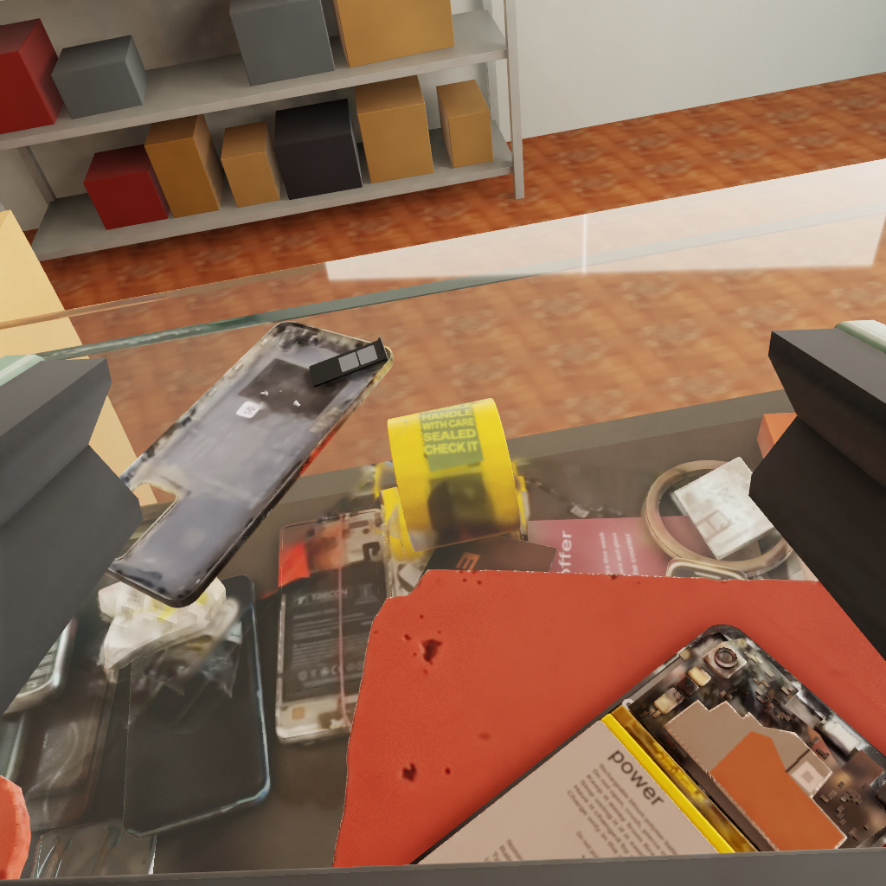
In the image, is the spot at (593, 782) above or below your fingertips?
below
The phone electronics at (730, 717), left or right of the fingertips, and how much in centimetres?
8.9 cm right
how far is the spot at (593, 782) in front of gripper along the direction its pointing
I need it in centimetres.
about 6.4 cm
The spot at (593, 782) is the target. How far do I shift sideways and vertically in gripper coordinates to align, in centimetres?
4.5 cm right, 14.5 cm down
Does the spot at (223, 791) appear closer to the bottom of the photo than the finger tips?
yes
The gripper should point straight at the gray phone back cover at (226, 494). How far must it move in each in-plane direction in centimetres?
9.3 cm left, 11.8 cm down
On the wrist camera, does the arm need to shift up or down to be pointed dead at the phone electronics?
down
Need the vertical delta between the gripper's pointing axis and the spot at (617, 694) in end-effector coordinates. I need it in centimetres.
13.8 cm down
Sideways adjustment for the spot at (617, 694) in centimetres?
5.8 cm right
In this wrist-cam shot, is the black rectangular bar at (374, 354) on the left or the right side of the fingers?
left
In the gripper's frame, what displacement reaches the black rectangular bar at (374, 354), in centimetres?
3.1 cm left, 7.5 cm down, 26.4 cm forward
